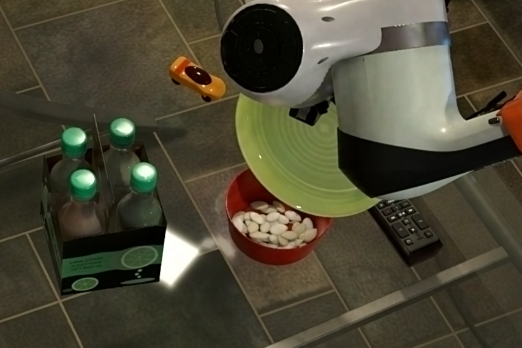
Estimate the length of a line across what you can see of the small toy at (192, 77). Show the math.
Real size ≈ 7.2 cm
Endpoints: (171, 65), (222, 95)
Size in the image = √((222 − 171)² + (95 − 65)²) = 59 px
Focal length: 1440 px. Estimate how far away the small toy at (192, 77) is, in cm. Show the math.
Depth = focal length × real size / size in the image = 1440 × 7.2 / 59 = 175.7 cm
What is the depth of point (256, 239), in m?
1.593
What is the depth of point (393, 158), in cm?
111.0
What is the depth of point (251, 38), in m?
1.105
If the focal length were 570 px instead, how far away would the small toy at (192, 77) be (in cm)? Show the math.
Depth = focal length × real size / size in the image = 570 × 7.2 / 59 = 69.6 cm
